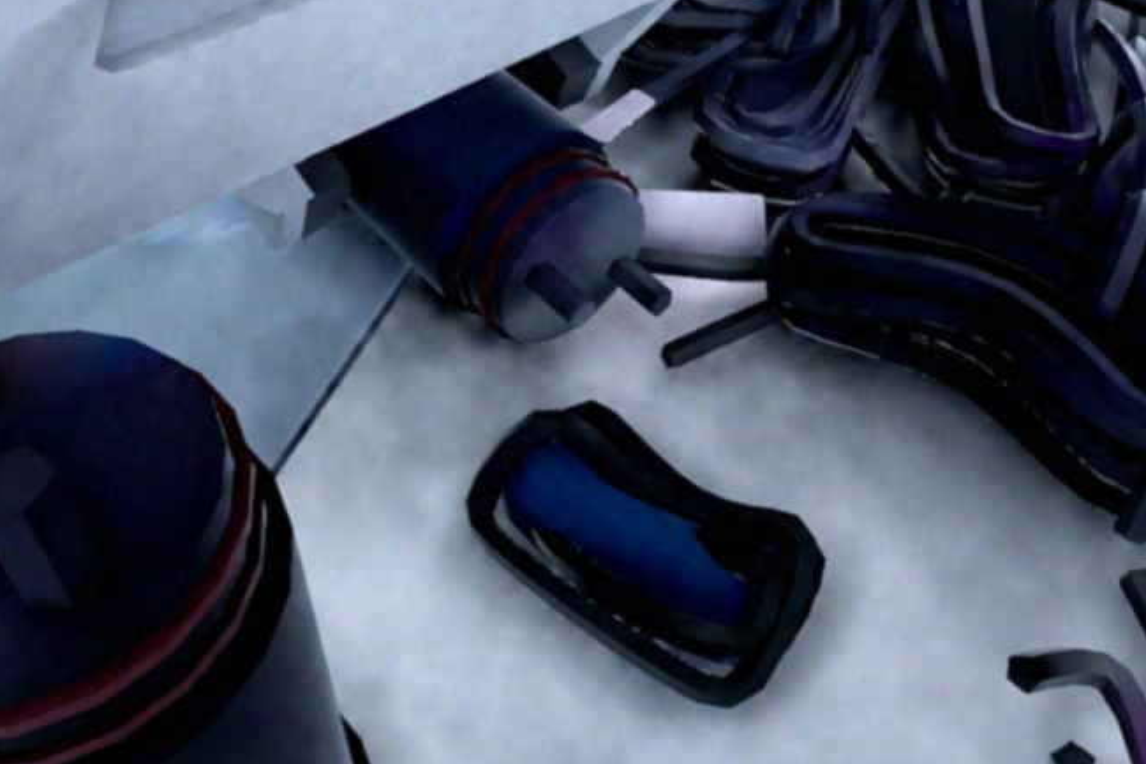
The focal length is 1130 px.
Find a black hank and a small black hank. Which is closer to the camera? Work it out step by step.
Black hank: at (852, 299), depth ~ 20.4 cm
Small black hank: at (725, 584), depth ~ 16.5 cm
Compare the depths: 16.5 < 20.4
Closer to the camera: small black hank
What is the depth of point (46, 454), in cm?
9.1
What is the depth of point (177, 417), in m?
0.093
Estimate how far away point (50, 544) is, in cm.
7.6
